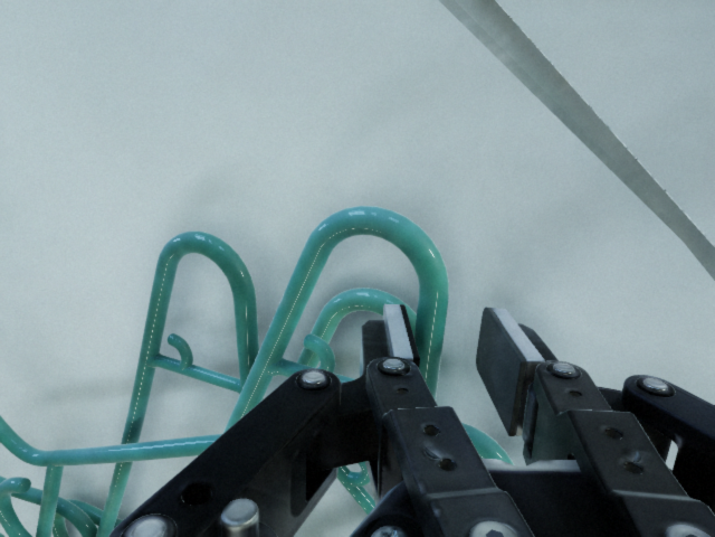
The spot at (129, 496) sits 31 cm from the camera.
The actual distance between the spot at (20, 316) and the green hanger @ (394, 229) is close to 25 cm.
The estimated depth of the spot at (266, 359) from the camera is 18 cm.
The range from the camera to the spot at (82, 2) is 21 cm.
The photo places the green hanger @ (394, 229) at a depth of 15 cm.
